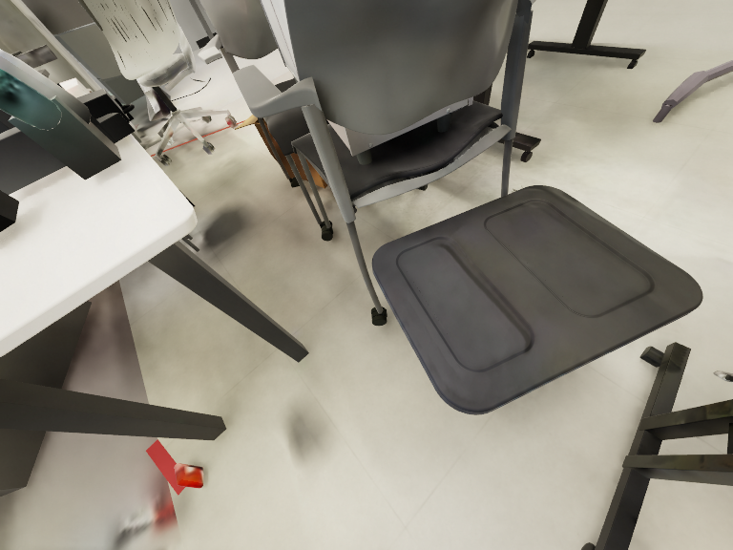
The spot at pixel (527, 66) sits deeper in the scene than the dark grey panel located at (498, 331), by 1140 mm.
The spot at pixel (234, 328) sits deeper in the scene than the spot at pixel (208, 448), by 221 mm.
The spot at pixel (248, 266) sits deeper in the scene than the spot at pixel (198, 387), by 275 mm.
The spot at pixel (203, 379) sits deeper in the scene than the spot at pixel (343, 512), by 275 mm.
The spot at pixel (198, 387) lies at a distance from the spot at pixel (343, 512) of about 617 mm.
The segment joining the dark grey panel located at (498, 331) and the spot at pixel (208, 448) has a length of 880 mm.
